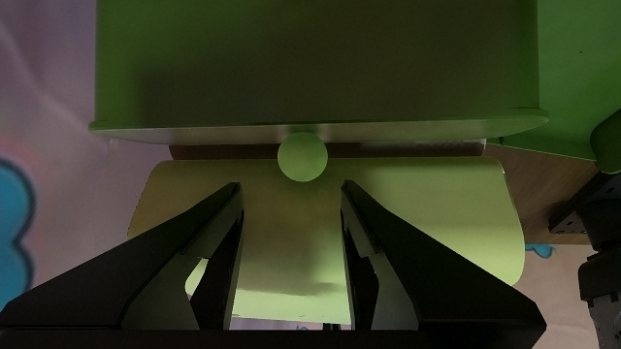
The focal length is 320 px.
How distant is the surface at column 528, row 194 from the surface at column 168, row 282? Spell it out.
Answer: Five hundred seventy-five millimetres.
Estimate how far from the lens the surface at column 406, row 91 is. Spell it out.
Answer: One hundred seventeen millimetres.
distance camera the surface at column 528, row 194
Spell it out.
Answer: Five hundred one millimetres.
From where this photo was taken, how far away is the surface at column 404, row 200? Spell it out.
Answer: One hundred fifty-six millimetres.
How far off is the surface at column 101, row 111 from whoever took this picture? Spell it out.
Answer: One hundred thirty-six millimetres.
Does the surface at column 604, row 250 appear deeper in the image than the surface at column 168, row 282?
Answer: Yes.
Find the depth of the surface at column 618, row 204. Spell it out.
Answer: Four hundred forty-six millimetres.
Say how far the surface at column 618, row 204 is from the surface at column 406, row 91. Spell it out.
Answer: Five hundred twenty-four millimetres.
